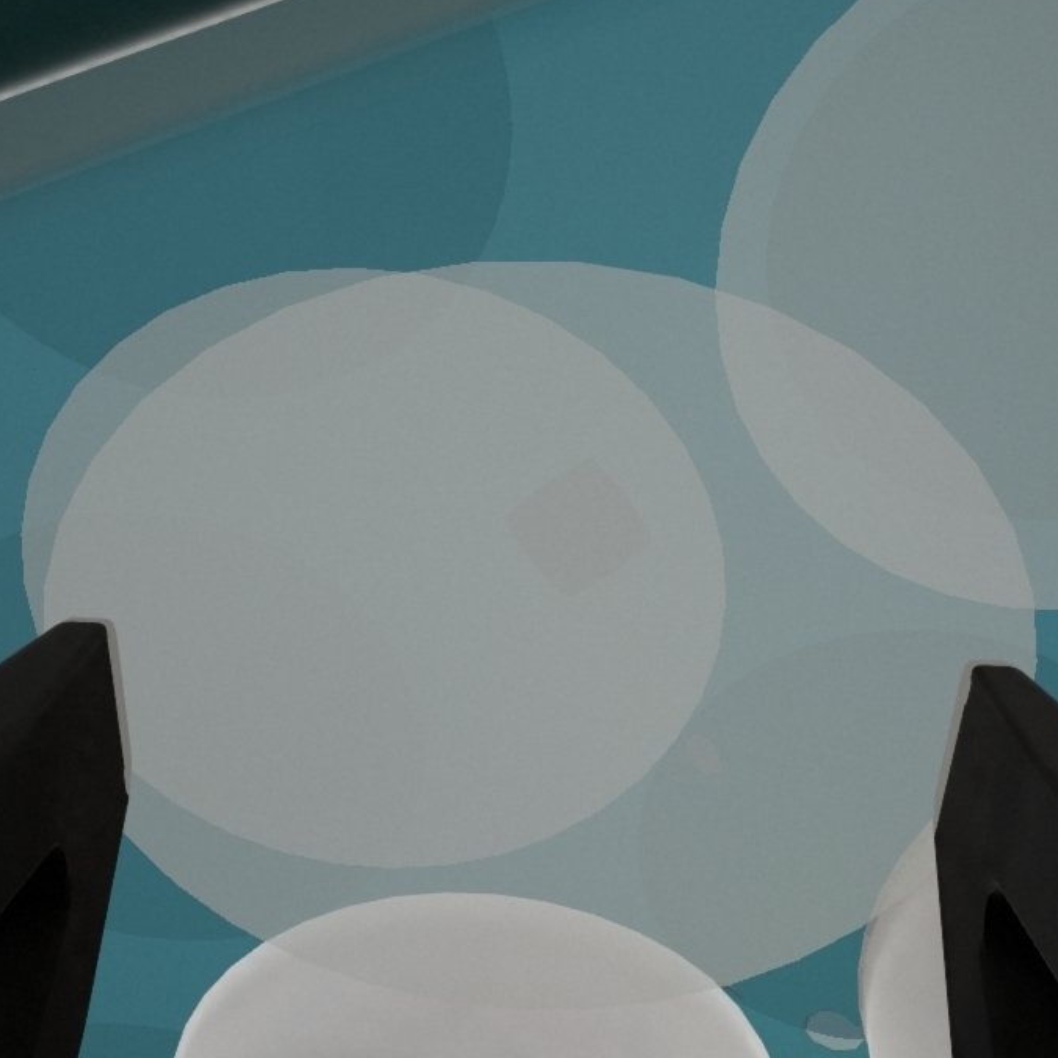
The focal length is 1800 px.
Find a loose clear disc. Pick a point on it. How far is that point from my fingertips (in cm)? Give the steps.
Where the fingertips would meet: pixel (538, 712), depth ≈ 11.8 cm
Loose clear disc: pixel (674, 721), depth ≈ 11.5 cm
Ahead = object depth − fingertip depth = 11.5 − 11.8 = -0.3 cm
Right of the fingertips ≈ 0.9 cm
Down from the fingertips ≈ 0.0 cm
Straight-line distance = √(ahead² + right² + down²) = √((-0.3)² + 0.9² + 0.0²) = 0.9 cm
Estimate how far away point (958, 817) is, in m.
0.114
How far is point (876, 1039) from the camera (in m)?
0.175
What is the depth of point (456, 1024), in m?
0.168
